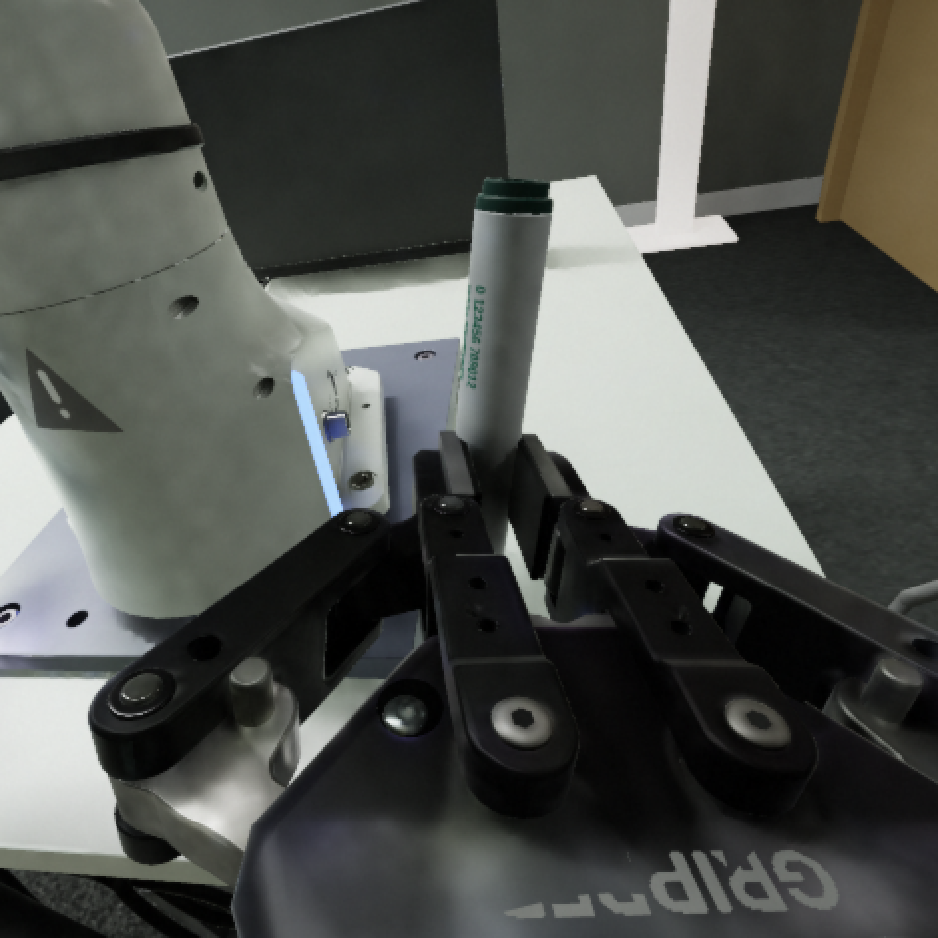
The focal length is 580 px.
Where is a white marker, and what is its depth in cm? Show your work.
Location: (506, 351)
Opposite edges: (462, 360), (529, 368)
Apparent span = √((529 - 462)² + (368 - 360)²) = 67 px
Actual span ≈ 1.6 cm
Distance = focal length · actual span / apparent span = 580 · 1.6 / 67 = 13.9 cm
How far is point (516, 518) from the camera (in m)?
0.147
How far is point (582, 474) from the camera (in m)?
0.335
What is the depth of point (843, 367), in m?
1.567
